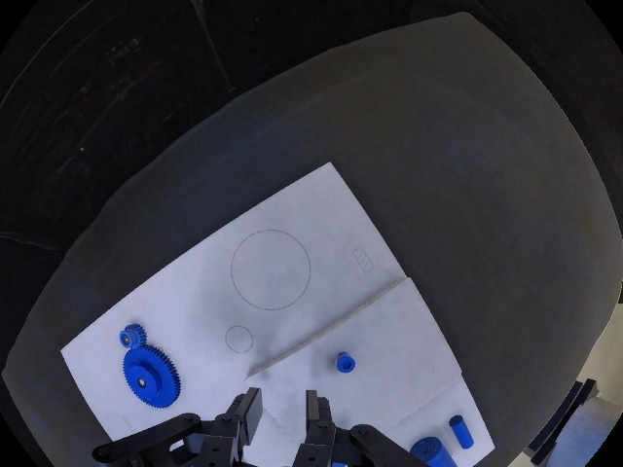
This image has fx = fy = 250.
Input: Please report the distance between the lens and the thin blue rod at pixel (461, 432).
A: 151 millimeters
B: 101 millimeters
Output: A
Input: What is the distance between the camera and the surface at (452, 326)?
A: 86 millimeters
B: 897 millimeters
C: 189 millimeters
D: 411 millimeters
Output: C
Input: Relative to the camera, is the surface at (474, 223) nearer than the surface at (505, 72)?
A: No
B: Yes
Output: B
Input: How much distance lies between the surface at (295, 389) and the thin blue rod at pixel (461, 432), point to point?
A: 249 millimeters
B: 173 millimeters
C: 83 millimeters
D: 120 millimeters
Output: B
